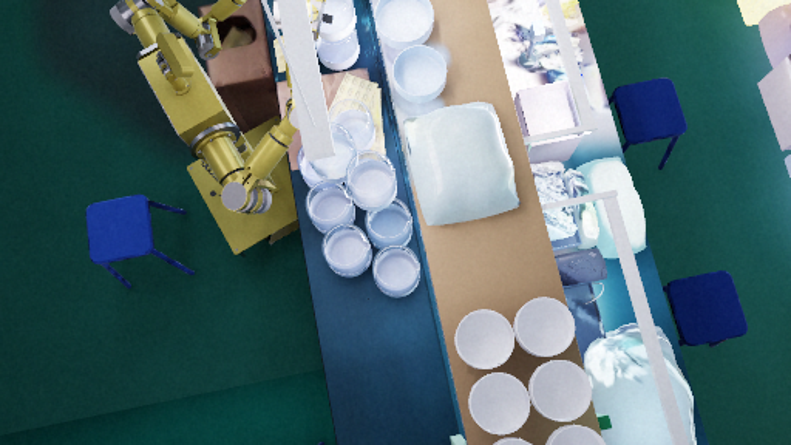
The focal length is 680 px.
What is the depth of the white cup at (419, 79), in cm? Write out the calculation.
True size ~ 20.4 cm
Edge pixels: (419, 45), (419, 103)
Size in the image = 103 - 45 = 58 px
Depth = focal length * true size / size in the image = 680 * 20.4 / 58 = 239.2 cm
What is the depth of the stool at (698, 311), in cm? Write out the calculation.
True size ~ 28.8 cm
Edge pixels: (673, 319), (739, 300)
Size in the image = sqrt((739 - 673)**2 + (319 - 300)**2) = 69 px
Depth = focal length * true size / size in the image = 680 * 28.8 / 69 = 283.8 cm
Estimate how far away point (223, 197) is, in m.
2.114
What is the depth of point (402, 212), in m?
2.649
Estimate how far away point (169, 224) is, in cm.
346.1
